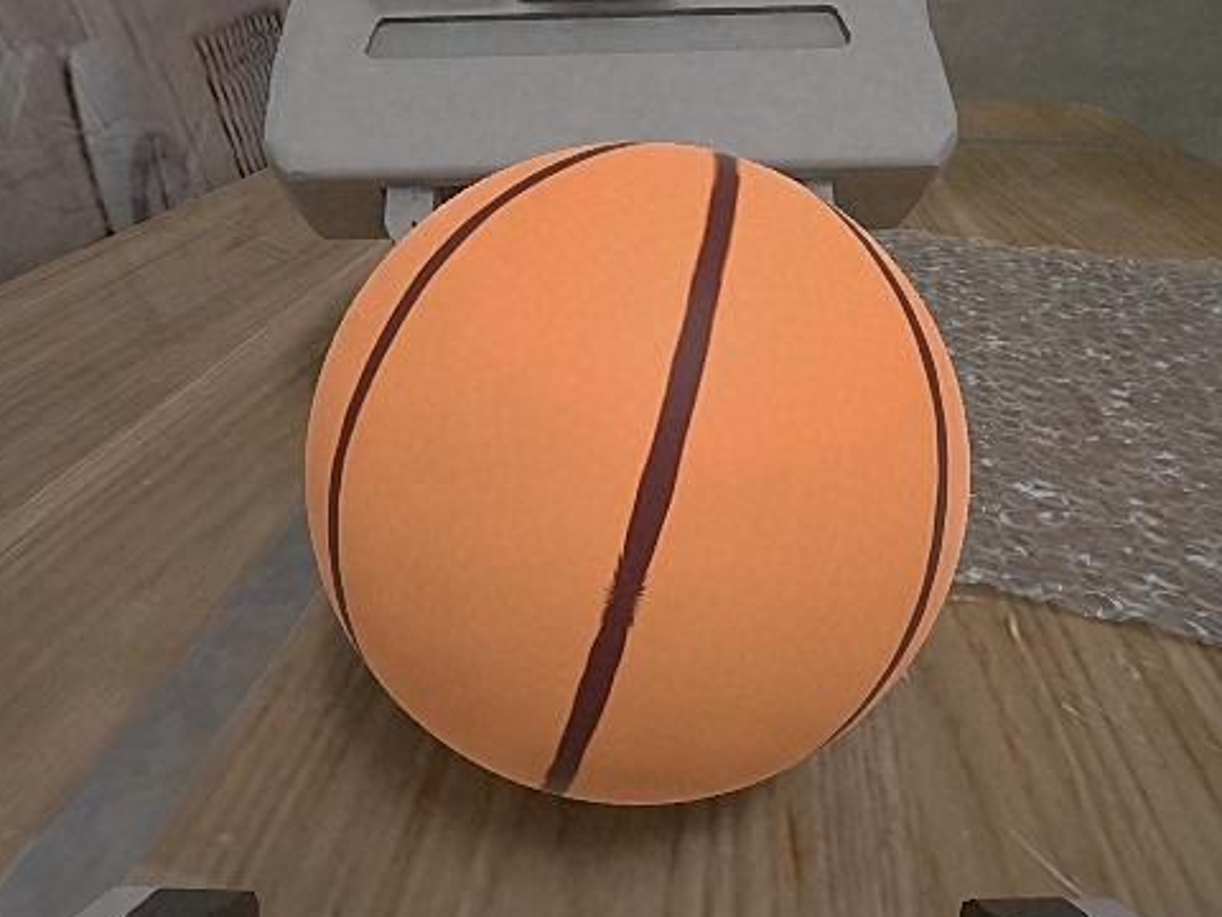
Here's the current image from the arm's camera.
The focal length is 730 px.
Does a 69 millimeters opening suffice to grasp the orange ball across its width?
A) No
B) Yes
A) No
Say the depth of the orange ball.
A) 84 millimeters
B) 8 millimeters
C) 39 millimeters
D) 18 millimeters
A) 84 millimeters
